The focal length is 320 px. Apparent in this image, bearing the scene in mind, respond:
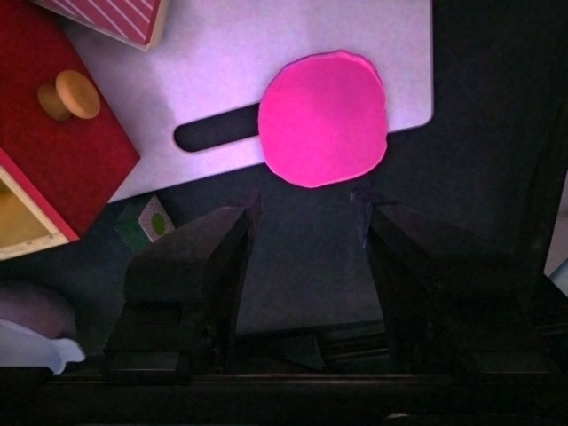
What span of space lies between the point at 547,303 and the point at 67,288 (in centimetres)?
76.3

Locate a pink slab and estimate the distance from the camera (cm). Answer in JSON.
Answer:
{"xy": [299, 127], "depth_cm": 21.4}

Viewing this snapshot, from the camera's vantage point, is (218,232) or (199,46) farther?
(199,46)

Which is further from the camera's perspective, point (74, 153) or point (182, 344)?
point (74, 153)

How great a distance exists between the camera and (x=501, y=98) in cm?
21.3

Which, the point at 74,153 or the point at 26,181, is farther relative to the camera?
the point at 74,153

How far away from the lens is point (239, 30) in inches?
7.33

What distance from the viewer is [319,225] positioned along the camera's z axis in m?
0.279

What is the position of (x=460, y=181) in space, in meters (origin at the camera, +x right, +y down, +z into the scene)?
(0.140, -0.025, 0.251)

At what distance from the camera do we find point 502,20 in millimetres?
186

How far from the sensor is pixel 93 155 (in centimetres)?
18.7

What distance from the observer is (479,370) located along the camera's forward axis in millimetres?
64

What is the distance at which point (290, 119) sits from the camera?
0.210m

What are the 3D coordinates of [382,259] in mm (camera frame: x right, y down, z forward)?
(38, 18, 122)

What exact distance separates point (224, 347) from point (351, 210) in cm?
8.0

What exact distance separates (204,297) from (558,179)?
0.296m

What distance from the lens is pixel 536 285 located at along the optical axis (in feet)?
1.059

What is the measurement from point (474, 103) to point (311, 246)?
16.7 centimetres
